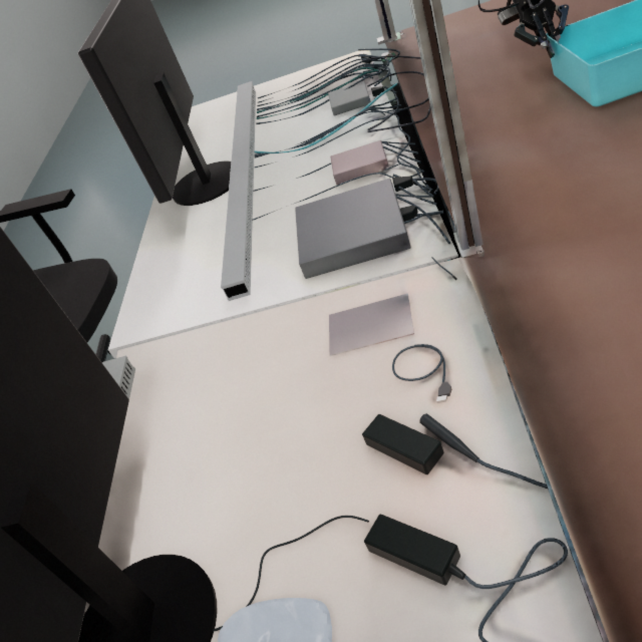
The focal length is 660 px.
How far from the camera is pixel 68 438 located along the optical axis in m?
0.828

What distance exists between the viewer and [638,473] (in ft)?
2.666

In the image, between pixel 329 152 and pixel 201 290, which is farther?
pixel 329 152

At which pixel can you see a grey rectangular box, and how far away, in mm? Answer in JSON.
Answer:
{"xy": [343, 105], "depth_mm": 1839}

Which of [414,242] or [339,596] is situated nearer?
[339,596]

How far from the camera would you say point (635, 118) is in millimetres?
1377

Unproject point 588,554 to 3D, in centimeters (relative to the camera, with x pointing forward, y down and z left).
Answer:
(75.5, 26.5, -30.4)

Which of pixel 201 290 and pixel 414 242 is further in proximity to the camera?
pixel 201 290

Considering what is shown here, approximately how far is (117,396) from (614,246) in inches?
33.10

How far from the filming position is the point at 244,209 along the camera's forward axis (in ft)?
5.054

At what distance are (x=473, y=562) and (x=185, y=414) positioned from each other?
0.561 meters

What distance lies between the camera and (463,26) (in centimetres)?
201.9

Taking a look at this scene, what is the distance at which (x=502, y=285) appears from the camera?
1.131m

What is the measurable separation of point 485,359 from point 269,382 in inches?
14.40

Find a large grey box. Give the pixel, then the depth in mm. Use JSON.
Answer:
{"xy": [357, 214], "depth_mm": 1374}

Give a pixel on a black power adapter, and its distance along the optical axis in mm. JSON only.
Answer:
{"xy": [376, 434], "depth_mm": 957}

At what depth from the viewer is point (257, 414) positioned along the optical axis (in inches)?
43.30

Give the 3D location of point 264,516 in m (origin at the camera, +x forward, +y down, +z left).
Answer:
(0.948, 0.279, 0.081)

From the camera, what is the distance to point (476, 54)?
6.045ft

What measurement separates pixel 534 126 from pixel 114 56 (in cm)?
91.2
